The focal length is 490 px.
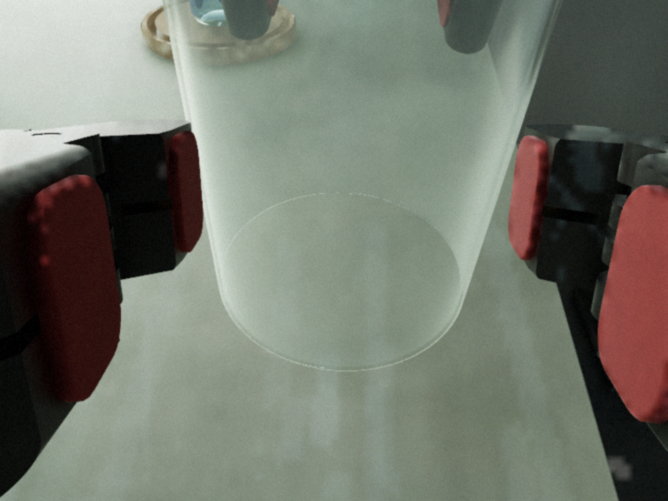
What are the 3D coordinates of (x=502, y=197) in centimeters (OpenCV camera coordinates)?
(12.3, -3.9, 36.3)

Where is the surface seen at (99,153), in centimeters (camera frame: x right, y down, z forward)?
(-5.2, -2.2, 11.1)

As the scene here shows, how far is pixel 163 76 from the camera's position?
1.592 ft

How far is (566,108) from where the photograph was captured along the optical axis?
1.701 metres

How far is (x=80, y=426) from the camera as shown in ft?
0.749

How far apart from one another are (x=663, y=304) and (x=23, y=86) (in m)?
0.540

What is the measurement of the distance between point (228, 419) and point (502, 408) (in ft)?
0.434

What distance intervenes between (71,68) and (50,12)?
17.0 cm

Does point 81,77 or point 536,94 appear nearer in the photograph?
point 81,77

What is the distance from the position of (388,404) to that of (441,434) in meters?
0.028

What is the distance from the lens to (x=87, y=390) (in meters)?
0.079

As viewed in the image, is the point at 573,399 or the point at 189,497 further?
the point at 573,399

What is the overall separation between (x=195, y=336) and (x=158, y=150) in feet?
0.519

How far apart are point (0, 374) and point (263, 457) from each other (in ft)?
0.577

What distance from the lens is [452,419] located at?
23.7 cm

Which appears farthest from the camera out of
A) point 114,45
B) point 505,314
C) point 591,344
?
point 591,344

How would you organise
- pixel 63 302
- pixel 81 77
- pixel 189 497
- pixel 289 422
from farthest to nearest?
pixel 81 77, pixel 289 422, pixel 189 497, pixel 63 302

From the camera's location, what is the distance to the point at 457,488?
0.214 m

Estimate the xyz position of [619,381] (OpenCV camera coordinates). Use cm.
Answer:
(4.8, 2.2, 8.2)

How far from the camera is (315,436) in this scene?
229 millimetres

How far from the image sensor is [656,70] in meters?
1.589

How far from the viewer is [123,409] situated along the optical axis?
0.771ft

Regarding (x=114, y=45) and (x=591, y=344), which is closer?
(x=114, y=45)
